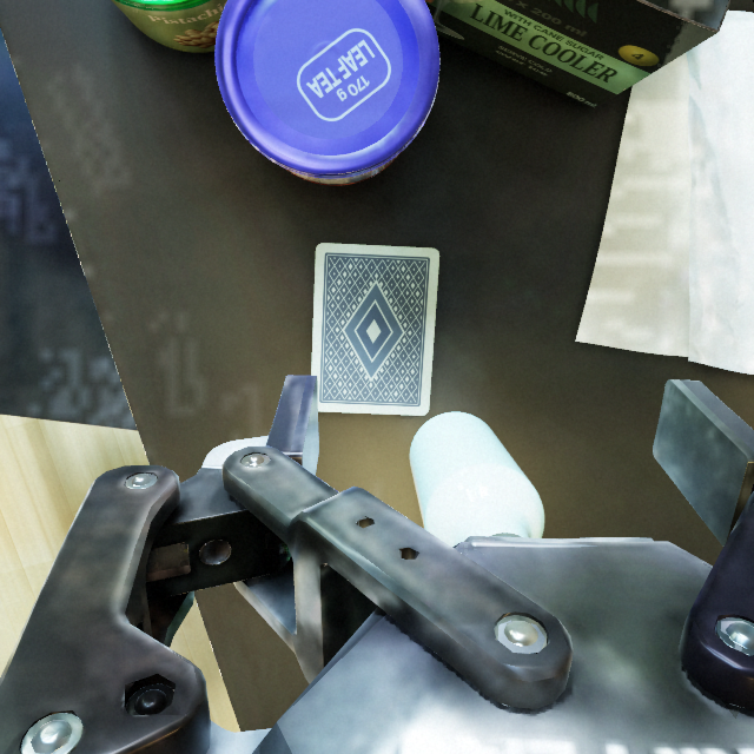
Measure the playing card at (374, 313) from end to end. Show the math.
Actual size ≈ 8.8 cm
Opposite edges: (370, 413), (377, 245)
Size in the image = √((377 - 370)² + (413 - 245)²) = 168 px
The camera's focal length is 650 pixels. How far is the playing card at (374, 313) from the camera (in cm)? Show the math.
Distance = focal length · actual size / size in the image = 650 · 8.8 / 168 = 34.0 cm
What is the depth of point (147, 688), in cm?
7.3
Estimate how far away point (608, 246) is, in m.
0.33
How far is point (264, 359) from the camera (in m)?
0.34
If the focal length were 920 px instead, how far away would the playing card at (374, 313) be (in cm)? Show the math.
Distance = focal length · actual size / size in the image = 920 · 8.8 / 168 = 48.2 cm
